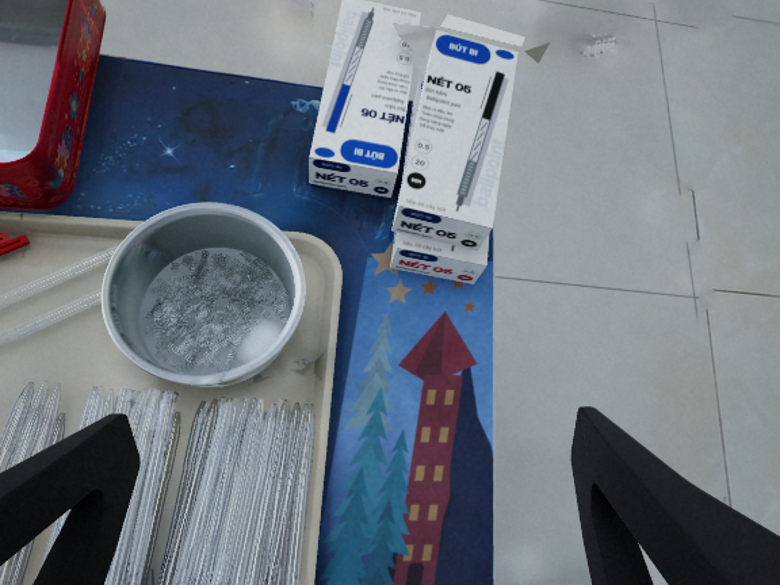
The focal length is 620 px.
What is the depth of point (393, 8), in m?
0.50
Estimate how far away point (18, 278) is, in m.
0.41
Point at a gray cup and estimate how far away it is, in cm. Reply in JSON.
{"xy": [123, 327], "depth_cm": 36.4}
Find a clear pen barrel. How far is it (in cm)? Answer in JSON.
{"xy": [278, 549], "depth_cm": 35.9}
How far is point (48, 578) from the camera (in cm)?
10.8
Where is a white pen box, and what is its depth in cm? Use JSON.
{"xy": [364, 83], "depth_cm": 47.3}
